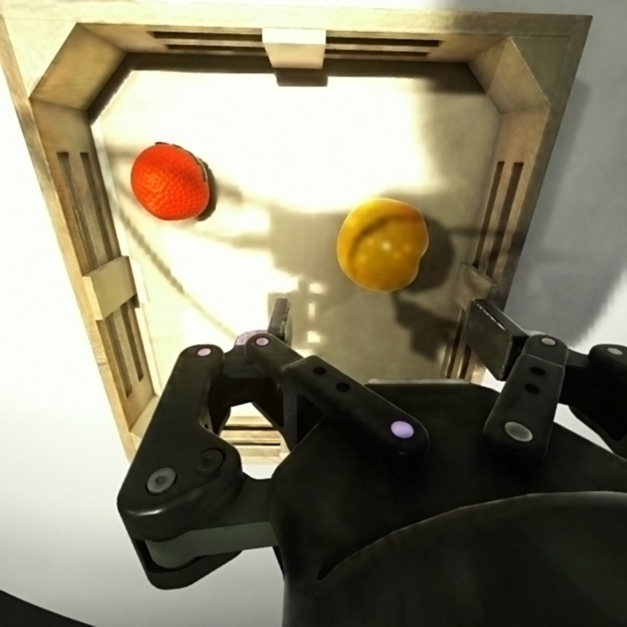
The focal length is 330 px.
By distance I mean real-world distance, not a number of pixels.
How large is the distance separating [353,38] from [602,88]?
0.169 meters

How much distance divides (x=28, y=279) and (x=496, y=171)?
14.09 inches

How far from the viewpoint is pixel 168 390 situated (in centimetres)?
8.9

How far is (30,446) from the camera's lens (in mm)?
339

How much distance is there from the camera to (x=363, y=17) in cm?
15.1

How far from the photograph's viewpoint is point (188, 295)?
26.1 cm

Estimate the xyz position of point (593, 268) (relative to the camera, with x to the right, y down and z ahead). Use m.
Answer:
(0.225, -0.036, 0.261)

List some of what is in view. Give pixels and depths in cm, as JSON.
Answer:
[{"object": "red fruit", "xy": [185, 190], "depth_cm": 19.6}, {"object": "round yellow fruit", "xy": [375, 233], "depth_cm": 19.0}]

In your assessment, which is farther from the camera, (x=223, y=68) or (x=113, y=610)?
(x=113, y=610)

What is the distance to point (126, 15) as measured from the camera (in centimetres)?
15.0

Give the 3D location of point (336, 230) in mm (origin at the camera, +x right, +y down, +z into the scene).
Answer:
(17, -61, 240)

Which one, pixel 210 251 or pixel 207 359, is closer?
pixel 207 359

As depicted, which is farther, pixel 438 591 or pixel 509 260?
pixel 509 260

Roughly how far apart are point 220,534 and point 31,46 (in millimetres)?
224

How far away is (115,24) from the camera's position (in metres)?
0.151

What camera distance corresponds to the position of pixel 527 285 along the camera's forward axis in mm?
267

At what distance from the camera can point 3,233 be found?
0.799 ft

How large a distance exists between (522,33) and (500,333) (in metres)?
0.145
